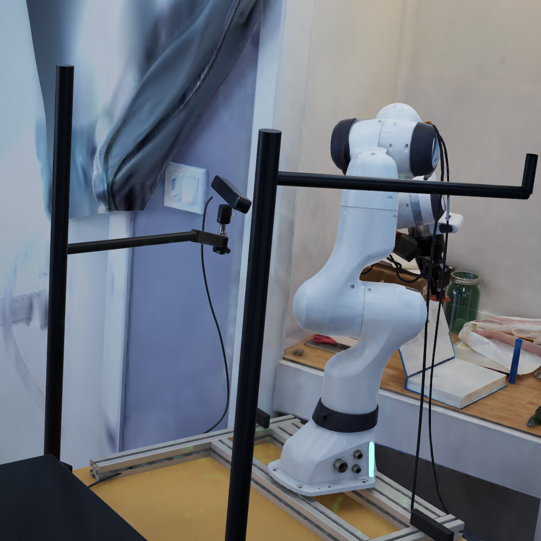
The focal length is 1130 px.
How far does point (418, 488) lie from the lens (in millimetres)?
3521

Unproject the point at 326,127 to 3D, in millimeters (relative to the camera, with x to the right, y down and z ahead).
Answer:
(147, -380, 3009)

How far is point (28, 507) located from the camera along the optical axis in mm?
1923

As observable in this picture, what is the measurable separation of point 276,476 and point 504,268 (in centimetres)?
129.0

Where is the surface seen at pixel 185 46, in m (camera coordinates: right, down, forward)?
(-0.205, -0.540, 2.734)

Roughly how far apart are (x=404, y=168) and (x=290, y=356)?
89.9 centimetres

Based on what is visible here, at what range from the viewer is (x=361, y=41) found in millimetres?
3067

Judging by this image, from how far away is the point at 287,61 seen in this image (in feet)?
8.731

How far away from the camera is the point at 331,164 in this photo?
3.080 meters

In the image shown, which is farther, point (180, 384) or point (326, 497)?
point (180, 384)

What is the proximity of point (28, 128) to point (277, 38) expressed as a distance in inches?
38.26

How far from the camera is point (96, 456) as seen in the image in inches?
132.53

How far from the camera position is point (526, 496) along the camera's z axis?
3323 mm

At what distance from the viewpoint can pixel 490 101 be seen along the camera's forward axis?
3153 millimetres

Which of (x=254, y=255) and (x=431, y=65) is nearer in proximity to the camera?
(x=254, y=255)

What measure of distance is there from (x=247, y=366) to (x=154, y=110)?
1.330 meters

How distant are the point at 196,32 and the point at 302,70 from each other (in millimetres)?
269

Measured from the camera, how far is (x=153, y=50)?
280.3cm

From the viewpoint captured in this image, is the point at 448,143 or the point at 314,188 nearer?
the point at 314,188

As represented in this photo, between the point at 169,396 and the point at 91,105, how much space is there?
796 mm

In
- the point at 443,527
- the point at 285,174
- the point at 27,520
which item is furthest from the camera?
the point at 443,527

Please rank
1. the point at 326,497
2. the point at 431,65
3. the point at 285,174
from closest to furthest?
the point at 285,174 → the point at 326,497 → the point at 431,65

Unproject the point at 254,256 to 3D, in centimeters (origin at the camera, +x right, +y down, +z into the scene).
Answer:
(-2.3, -1.9, 158.2)
